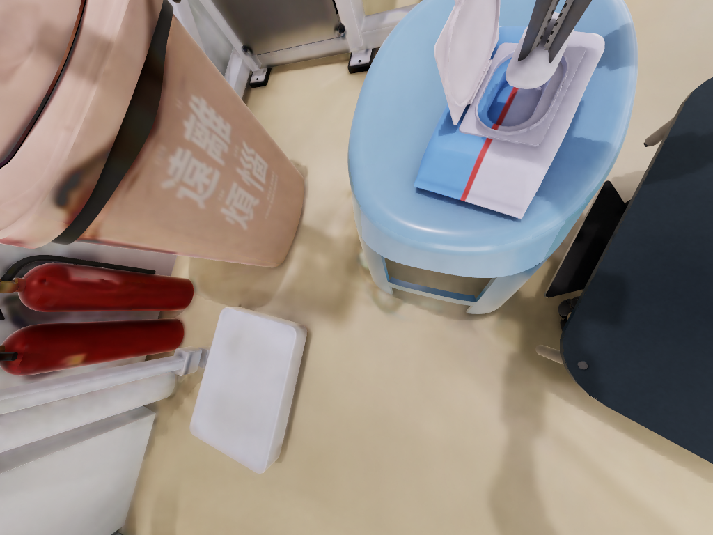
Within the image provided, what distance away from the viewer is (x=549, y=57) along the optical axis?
0.442ft

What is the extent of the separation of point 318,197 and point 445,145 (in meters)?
0.67

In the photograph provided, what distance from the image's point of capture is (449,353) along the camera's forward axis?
58.3 centimetres

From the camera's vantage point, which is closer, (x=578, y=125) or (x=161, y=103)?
(x=578, y=125)

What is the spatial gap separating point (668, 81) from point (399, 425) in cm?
110.2

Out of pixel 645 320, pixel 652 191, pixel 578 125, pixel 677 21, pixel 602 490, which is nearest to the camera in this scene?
pixel 578 125

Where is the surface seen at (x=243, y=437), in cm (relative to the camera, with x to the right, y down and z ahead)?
(-32.0, 48.0, 61.8)

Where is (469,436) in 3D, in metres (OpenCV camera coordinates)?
(0.279, 0.416, 0.538)

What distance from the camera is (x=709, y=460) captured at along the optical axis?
0.26 metres

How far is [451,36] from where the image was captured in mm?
136

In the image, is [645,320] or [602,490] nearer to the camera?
[645,320]

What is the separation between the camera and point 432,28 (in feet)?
0.83

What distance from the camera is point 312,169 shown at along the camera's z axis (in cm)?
82.8

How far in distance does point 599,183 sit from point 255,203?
629 millimetres

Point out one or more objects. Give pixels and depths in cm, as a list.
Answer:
- white scale platform (255,381): 63.7 cm
- red fire extinguisher (76,345): 61.0 cm

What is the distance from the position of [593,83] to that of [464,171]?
0.461 ft

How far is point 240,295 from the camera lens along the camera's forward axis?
2.721ft

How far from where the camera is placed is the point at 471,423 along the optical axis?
21.34 inches
